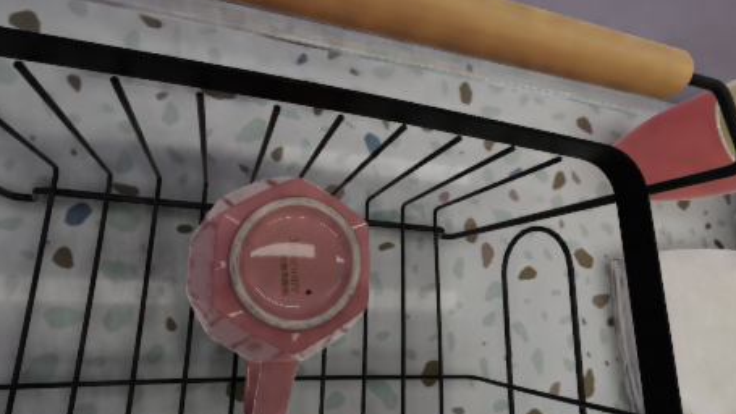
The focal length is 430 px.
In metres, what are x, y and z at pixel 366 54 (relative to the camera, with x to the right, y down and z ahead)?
(-0.002, -0.130, 0.367)

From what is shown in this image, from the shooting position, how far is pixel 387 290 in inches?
12.22

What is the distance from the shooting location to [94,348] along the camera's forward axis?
24.2 cm

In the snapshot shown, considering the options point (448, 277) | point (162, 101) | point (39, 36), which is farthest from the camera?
point (448, 277)

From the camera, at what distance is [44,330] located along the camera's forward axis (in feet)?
0.78

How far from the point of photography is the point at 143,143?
0.19m

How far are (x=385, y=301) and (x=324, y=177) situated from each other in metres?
0.10

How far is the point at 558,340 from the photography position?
1.153ft

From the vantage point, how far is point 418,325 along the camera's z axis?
0.31 metres

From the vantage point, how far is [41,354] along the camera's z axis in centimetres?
23.3

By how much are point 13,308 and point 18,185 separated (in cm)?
7.0

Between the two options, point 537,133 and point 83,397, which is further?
point 83,397

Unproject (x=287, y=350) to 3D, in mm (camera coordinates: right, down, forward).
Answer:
(-28, 50, 149)

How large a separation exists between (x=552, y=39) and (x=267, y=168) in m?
0.21

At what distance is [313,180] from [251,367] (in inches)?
5.28

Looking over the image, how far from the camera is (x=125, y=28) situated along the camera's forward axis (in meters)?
0.28

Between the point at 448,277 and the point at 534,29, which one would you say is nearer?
the point at 534,29
